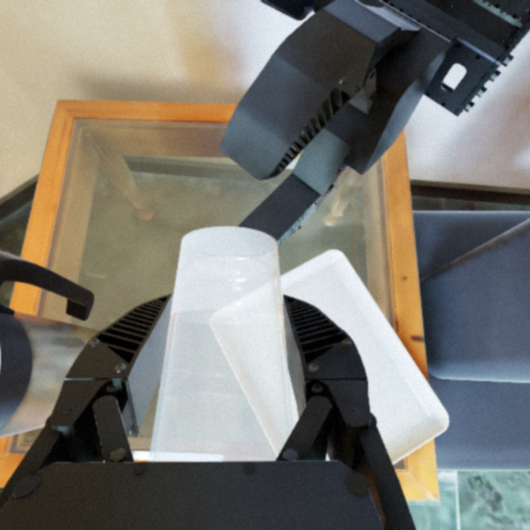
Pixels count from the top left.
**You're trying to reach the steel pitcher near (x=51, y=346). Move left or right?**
Left, judging by the image.

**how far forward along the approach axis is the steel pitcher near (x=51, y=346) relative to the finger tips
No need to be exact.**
8 centimeters more.

